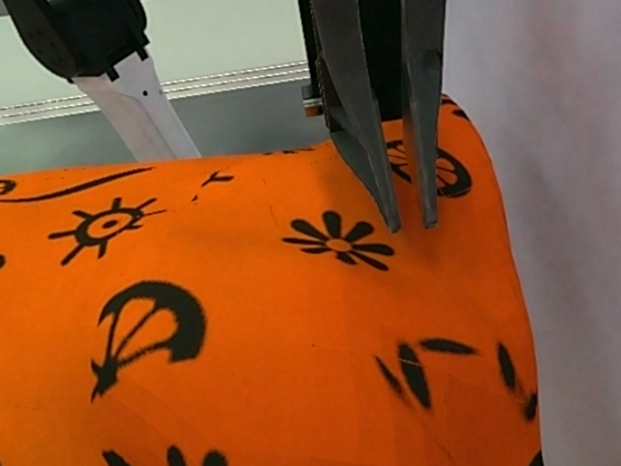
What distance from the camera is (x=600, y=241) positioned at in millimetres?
309

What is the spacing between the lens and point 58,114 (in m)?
1.140

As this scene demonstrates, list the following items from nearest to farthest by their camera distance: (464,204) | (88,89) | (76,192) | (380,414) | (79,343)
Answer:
(380,414) → (79,343) → (464,204) → (76,192) → (88,89)

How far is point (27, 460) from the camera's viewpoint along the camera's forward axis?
250 millimetres

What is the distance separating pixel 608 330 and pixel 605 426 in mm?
81

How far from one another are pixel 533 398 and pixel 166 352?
0.167m

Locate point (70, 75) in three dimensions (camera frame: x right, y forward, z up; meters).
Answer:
(-0.213, 0.517, 0.144)

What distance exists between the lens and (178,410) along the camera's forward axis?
20.2 cm

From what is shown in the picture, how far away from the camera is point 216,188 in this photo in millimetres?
331

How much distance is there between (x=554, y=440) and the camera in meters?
0.469

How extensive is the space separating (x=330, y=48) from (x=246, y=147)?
760 mm

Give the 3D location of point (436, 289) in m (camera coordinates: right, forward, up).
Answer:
(0.062, 0.256, -0.027)

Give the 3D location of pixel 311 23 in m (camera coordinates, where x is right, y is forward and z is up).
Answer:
(0.001, 0.272, 0.107)

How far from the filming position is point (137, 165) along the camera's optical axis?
398 millimetres

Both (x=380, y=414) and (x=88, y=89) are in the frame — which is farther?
(x=88, y=89)

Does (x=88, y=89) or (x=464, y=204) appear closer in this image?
(x=464, y=204)

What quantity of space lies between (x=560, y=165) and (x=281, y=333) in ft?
0.775

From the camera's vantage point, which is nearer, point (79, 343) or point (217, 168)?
point (79, 343)

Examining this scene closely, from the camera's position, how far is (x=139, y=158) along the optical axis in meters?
0.609

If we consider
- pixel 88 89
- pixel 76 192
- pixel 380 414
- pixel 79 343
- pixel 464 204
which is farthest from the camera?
pixel 88 89

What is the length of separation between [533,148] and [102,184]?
302 millimetres

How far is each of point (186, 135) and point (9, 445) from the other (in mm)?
401

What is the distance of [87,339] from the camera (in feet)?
0.782
